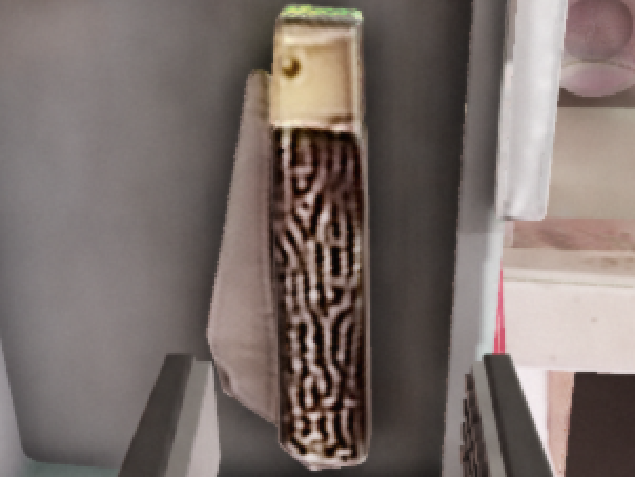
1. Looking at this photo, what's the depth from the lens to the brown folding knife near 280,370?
21.2 cm
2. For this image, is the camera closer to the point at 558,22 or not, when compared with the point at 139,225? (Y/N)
Y
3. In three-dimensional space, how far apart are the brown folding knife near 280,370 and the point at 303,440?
1.8 cm
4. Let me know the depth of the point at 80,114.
20.2 cm
